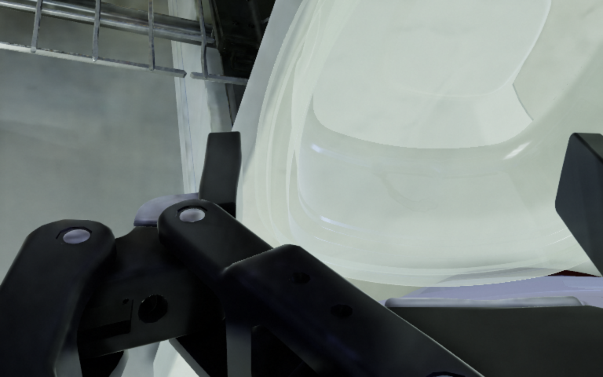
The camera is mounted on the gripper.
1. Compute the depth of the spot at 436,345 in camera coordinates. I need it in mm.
82 millimeters
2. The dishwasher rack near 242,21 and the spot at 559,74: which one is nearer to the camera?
the spot at 559,74
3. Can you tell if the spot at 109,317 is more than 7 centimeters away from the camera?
yes
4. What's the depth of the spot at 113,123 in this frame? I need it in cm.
63.0 centimeters
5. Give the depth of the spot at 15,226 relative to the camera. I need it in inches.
20.1 inches
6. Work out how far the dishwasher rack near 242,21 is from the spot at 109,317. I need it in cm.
47.2 centimeters
